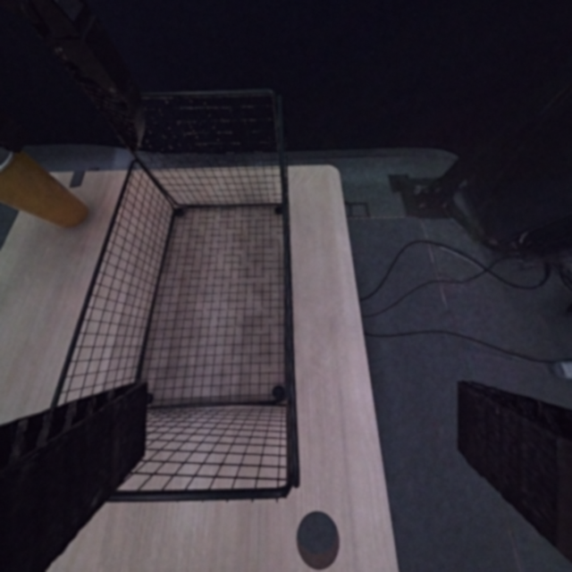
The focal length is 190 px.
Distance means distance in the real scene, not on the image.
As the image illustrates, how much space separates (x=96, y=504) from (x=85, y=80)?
0.779 ft

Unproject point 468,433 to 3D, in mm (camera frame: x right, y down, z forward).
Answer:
(59, 47, 60)

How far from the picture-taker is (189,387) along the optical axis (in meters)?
0.248

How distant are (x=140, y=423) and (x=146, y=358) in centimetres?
25.0

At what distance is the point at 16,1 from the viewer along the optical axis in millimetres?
99

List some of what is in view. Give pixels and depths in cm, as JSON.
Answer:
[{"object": "black wire basket", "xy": [180, 494], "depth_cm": 9.5}]

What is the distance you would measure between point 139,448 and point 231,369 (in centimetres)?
20.3

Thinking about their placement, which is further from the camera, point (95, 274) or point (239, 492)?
point (95, 274)

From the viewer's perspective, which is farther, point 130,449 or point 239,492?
point 239,492

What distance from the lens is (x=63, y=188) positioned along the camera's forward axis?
11.93 inches

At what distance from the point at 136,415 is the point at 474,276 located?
4.417ft

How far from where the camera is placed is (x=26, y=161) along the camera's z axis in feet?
0.836

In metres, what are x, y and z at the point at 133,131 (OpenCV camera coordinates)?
(-0.133, -0.134, 0.163)

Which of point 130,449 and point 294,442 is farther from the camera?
point 294,442

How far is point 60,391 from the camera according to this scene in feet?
0.534

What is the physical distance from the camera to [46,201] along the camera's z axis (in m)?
0.283

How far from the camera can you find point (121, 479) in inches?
2.18

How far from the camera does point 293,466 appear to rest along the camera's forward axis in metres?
0.099
